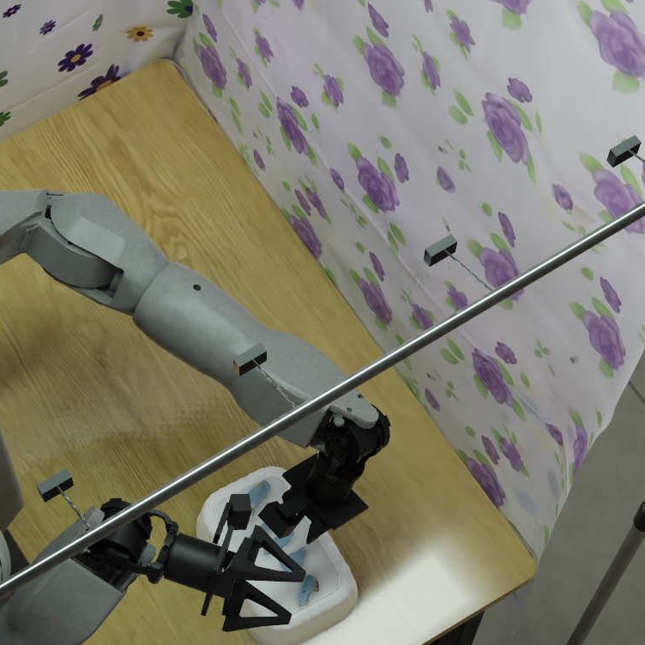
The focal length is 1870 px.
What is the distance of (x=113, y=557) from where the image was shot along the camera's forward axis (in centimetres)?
214.4

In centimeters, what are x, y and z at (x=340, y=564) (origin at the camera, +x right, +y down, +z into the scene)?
(2.4, 33.7, 259.1)

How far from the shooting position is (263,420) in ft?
7.730

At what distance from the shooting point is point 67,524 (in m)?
2.673

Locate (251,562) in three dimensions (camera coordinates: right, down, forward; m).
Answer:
(-0.080, 0.272, 2.110)

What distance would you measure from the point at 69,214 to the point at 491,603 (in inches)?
32.62

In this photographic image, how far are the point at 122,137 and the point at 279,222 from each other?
0.289m

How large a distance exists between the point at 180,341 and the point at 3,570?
0.458 m

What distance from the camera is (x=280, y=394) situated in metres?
2.316

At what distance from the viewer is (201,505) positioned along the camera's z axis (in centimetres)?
269.2

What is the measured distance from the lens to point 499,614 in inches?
134.33

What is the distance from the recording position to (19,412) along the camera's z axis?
2745 mm

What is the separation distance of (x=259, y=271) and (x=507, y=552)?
1.886 ft

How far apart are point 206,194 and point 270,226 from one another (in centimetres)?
11.4

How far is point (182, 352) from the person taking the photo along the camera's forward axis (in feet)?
7.719

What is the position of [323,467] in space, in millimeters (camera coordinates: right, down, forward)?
(2, 184, 2364)

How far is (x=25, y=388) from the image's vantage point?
9.063 ft

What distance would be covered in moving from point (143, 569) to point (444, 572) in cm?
65.4
